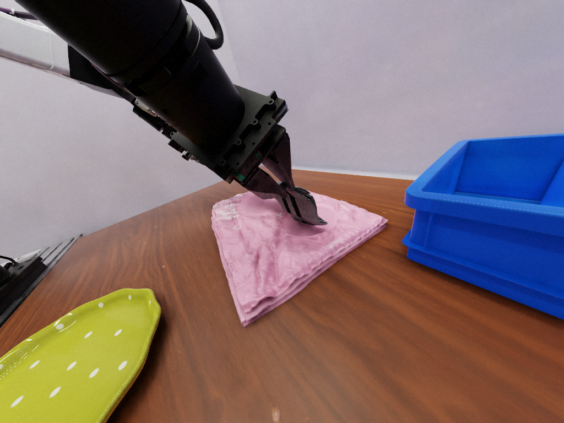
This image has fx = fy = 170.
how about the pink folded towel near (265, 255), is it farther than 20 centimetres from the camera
Yes
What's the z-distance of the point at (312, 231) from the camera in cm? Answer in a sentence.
The z-distance from the camera to the point at (312, 231) is 27.3 centimetres.
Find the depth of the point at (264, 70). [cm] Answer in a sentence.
The point at (264, 70) sits 60.5 centimetres from the camera.
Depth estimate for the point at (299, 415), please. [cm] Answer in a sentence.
In this image, the depth of the point at (299, 415) is roughly 11.4 centimetres.
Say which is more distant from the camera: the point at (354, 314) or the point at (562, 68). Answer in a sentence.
From the camera's viewpoint, the farther of the point at (354, 314) and the point at (562, 68) is the point at (562, 68).
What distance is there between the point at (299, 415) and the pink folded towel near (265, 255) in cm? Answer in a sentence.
The vector from the point at (299, 415) to the pink folded towel near (265, 255) has a length of 15.0 centimetres.
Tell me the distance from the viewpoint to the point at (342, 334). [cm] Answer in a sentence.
The point at (342, 334) has a depth from the camera of 14.8 centimetres.
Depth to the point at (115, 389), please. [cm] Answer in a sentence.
From where the picture was taken, the point at (115, 389) is about 14.5 centimetres away.
